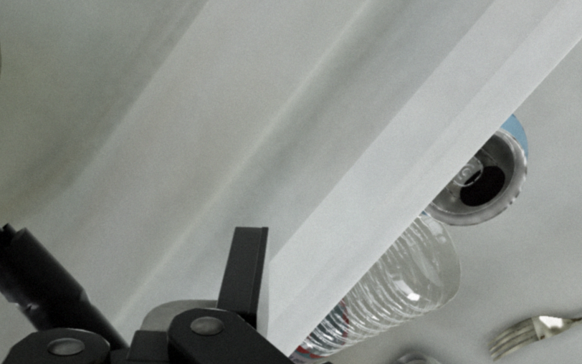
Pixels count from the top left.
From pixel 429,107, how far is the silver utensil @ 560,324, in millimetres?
412 millimetres
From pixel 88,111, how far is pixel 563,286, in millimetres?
355 millimetres
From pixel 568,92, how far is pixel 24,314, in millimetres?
417 millimetres
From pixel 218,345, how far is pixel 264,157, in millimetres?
107 millimetres
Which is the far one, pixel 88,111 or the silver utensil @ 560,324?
the silver utensil @ 560,324
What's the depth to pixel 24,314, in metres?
0.134 metres
